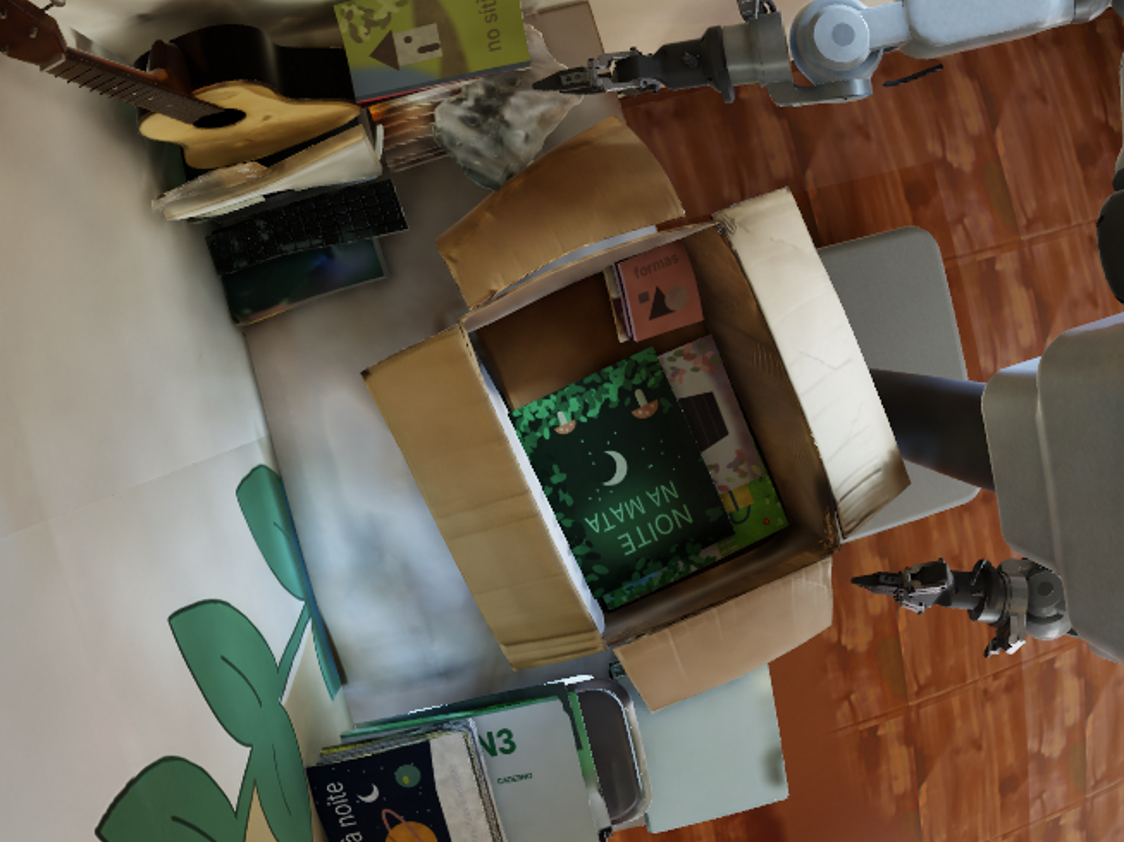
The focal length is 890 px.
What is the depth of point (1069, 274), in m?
1.823
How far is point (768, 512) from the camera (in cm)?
113.5
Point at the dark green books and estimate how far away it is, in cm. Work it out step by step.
Location: (630, 426)
Opposite edges: (579, 380), (666, 566)
Span in the image = sqrt((666 - 579)^2 + (566 - 380)^2) = 205 px
Real span ≈ 27.2 cm
Distance = focal length * real span / span in the image = 890 * 27.2 / 205 = 118.1 cm
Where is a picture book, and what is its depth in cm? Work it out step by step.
Location: (699, 367)
Opposite edges: (684, 346), (743, 485)
Span in the image = sqrt((743 - 684)^2 + (485 - 346)^2) = 151 px
Real span ≈ 20.0 cm
Distance = focal length * real span / span in the image = 890 * 20.0 / 151 = 117.9 cm
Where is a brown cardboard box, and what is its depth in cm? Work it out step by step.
Location: (837, 408)
Opposite edges: (432, 518), (844, 311)
Span in the image = sqrt((844 - 432)^2 + (518 - 311)^2) = 461 px
Real span ≈ 55.5 cm
Distance = focal length * real span / span in the image = 890 * 55.5 / 461 = 107.1 cm
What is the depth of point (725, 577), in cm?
108.4
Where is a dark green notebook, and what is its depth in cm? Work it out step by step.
Location: (358, 260)
Opposite edges: (227, 302), (381, 251)
Span in the image = sqrt((381 - 227)^2 + (302 - 251)^2) = 162 px
Real span ≈ 21.8 cm
Distance = focal length * real span / span in the image = 890 * 21.8 / 162 = 119.8 cm
